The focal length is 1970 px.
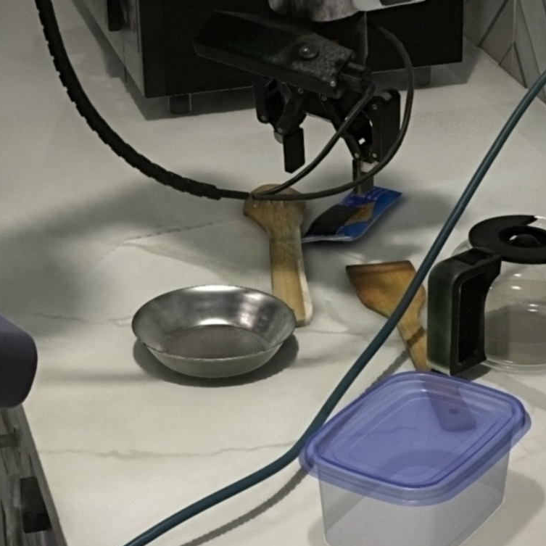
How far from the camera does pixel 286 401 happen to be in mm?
1534

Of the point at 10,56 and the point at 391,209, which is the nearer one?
the point at 391,209

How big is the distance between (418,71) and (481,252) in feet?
2.19

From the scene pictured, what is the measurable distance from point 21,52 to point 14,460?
65.5 centimetres

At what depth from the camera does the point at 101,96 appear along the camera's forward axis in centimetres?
216.6

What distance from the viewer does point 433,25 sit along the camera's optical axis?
2.12 metres

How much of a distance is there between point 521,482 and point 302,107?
0.43 meters

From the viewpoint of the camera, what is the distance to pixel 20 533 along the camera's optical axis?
154.9 cm

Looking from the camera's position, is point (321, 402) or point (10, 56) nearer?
point (321, 402)

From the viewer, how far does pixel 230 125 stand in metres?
2.08

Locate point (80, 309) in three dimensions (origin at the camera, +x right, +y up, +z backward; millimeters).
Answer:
(-164, -32, -1687)

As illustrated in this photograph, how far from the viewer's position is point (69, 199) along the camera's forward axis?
6.253 ft

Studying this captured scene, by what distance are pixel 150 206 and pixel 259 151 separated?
0.17 m

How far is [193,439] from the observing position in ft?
4.87

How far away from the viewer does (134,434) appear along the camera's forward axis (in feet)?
4.89

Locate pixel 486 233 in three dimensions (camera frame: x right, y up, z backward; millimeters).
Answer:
(170, 31, -1575)

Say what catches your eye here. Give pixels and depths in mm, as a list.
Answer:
- metal bowl (219, 322): 1652 mm
- blue container lid (438, 442): 1338 mm
- blue cable (335, 396): 1476 mm

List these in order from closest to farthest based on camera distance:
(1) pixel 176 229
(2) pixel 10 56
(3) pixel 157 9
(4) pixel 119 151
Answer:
(4) pixel 119 151 < (1) pixel 176 229 < (3) pixel 157 9 < (2) pixel 10 56
